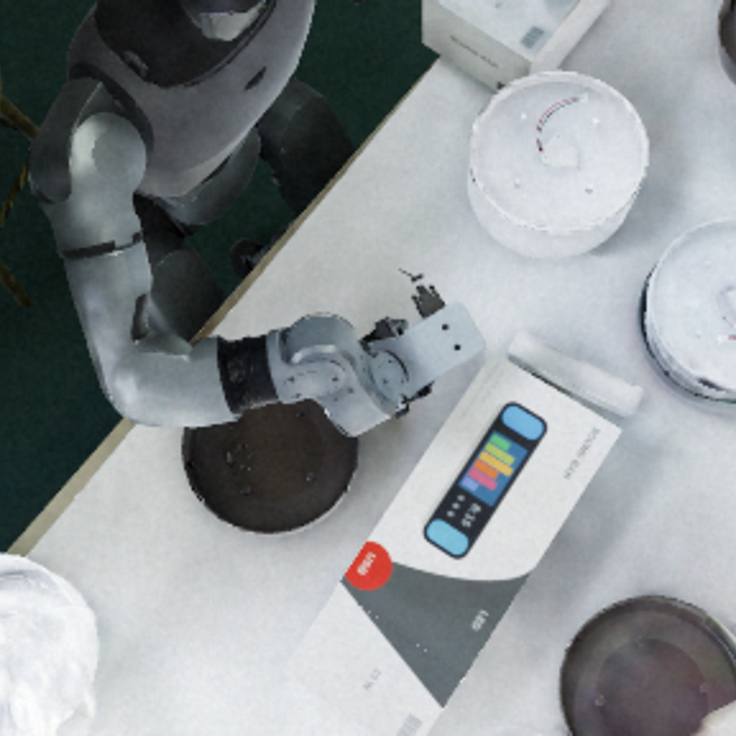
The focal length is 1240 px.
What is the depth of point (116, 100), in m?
0.962
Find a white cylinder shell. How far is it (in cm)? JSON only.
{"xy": [517, 233], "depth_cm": 121.6}
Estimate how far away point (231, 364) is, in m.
0.976
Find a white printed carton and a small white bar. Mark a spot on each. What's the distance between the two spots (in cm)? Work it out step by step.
White printed carton: at (382, 660), depth ≈ 108.5 cm
Small white bar: at (545, 359), depth ≈ 121.5 cm
Gap across the image ≈ 31.5 cm
Depth gap = 121.5 − 108.5 = 13.0 cm
Total distance = √(gap across the image² + depth gap²) = √(31.5² + 13.0²) = 34.1 cm
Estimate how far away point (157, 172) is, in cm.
105.8
